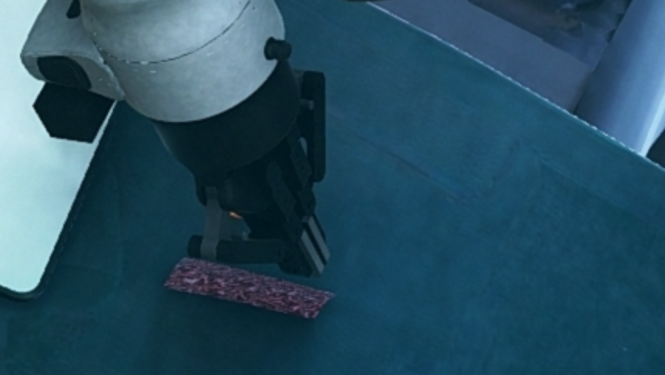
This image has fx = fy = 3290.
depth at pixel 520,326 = 6.2ft.
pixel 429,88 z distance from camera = 6.4ft.
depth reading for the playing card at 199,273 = 6.0ft.
